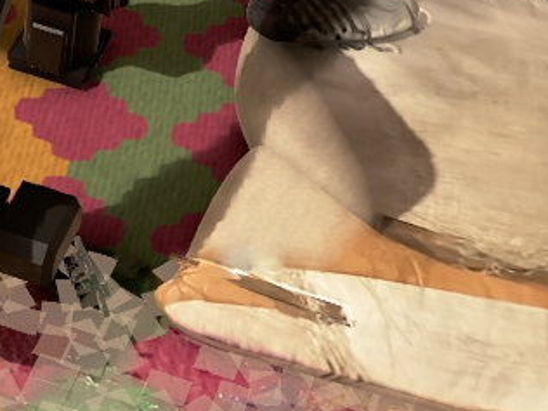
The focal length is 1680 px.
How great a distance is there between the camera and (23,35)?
1.280 m

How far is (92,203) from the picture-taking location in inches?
46.65

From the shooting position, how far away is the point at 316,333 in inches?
42.99

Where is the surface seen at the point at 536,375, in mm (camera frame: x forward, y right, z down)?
(1097, 169, 109)

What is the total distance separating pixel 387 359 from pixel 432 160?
0.175 m

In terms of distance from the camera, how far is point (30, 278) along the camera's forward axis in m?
1.007

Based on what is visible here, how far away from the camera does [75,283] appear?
3.631 feet

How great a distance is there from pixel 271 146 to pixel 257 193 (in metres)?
0.054

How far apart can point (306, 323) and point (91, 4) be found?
0.300 m

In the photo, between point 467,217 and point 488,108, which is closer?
point 467,217

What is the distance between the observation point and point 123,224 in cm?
117.6

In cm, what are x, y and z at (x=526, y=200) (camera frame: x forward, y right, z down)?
(118.8, 17.7, -0.4)

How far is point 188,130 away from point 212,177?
0.168ft

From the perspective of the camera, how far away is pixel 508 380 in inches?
43.04

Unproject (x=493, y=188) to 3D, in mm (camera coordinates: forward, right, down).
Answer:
(1190, 154, -12)

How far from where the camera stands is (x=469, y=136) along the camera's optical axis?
4.025 ft

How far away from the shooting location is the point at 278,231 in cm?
113.1

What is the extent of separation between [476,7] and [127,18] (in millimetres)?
280

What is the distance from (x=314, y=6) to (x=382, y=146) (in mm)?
150
